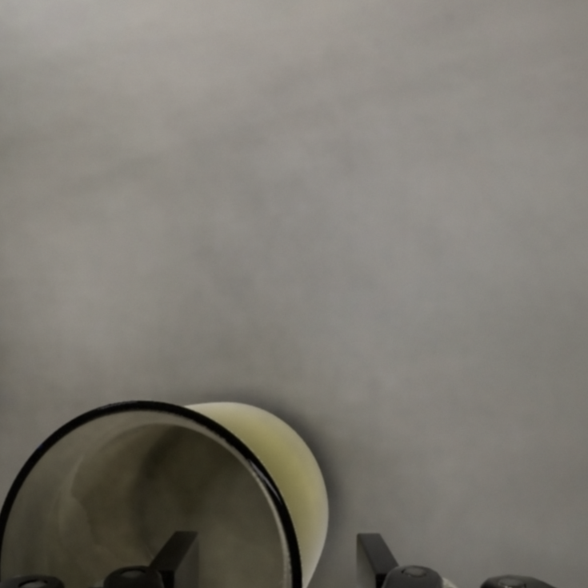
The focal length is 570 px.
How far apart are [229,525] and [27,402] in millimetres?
117

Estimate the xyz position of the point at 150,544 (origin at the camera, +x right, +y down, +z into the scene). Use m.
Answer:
(-0.061, 0.105, 0.240)

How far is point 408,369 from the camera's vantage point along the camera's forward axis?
0.238m

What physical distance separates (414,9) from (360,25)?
2.5 cm

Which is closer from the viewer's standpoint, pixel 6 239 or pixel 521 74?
pixel 521 74

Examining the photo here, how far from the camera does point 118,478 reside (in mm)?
227

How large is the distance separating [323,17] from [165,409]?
0.197 meters

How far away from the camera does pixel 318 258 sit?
25.2 cm

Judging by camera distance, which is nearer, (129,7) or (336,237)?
(336,237)

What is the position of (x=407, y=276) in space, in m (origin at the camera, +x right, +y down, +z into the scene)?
(0.048, -0.007, 0.242)

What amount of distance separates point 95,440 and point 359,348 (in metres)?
0.112

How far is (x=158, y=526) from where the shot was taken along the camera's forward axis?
24.1 centimetres

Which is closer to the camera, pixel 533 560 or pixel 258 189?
pixel 533 560

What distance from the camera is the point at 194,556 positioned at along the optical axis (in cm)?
15.4

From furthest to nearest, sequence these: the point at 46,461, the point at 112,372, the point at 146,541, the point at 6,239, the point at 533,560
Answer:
1. the point at 6,239
2. the point at 112,372
3. the point at 146,541
4. the point at 533,560
5. the point at 46,461

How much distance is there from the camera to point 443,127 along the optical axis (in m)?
0.247

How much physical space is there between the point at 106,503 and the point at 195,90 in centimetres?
18.9

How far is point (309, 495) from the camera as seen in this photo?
19.9cm

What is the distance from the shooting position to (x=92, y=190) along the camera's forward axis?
0.281 metres

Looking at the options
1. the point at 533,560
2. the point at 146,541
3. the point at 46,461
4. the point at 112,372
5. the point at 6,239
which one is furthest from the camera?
the point at 6,239

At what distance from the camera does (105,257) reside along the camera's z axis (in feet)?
0.901

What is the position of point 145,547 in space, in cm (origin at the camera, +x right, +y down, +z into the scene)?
(-6.2, 10.6, 23.9)

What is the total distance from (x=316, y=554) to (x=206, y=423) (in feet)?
0.241
